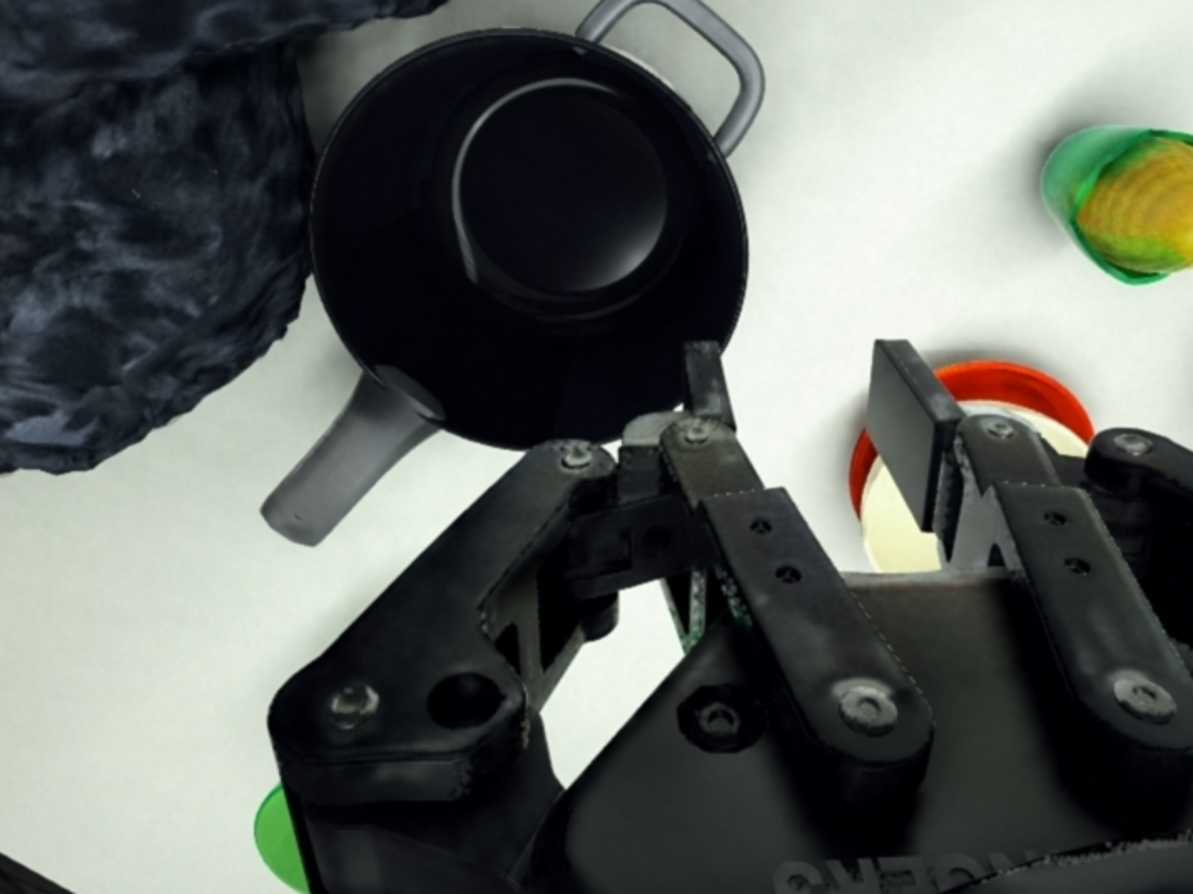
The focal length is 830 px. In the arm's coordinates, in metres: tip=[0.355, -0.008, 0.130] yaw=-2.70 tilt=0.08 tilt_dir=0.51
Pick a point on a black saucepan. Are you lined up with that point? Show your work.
Black saucepan: at (477, 211)
Where the gripper would land: (745, 220)
Offset right in the picture ≈ -0.096 m
Offset up in the picture ≈ 0.002 m
Picture right, in the arm's axes = (cos(yaw), sin(yaw)) = (cos(-2.70), sin(-2.70)) = (-0.904, -0.427)
Picture up, in the arm's axes = (-sin(yaw), cos(yaw)) = (0.427, -0.904)
Move = offset right · picture right + offset up · picture up = -0.096 · (-0.904, -0.427) + 0.002 · (0.427, -0.904) = (0.088, 0.039) m
Target = tip + move = (0.355, -0.008) + (0.088, 0.039) = (0.443, 0.031) m
Length of the move = √(0.088² + 0.039²) = 0.096 m
Lined up (within 0.02 m)? 0.096 ≥ 0.02, so no
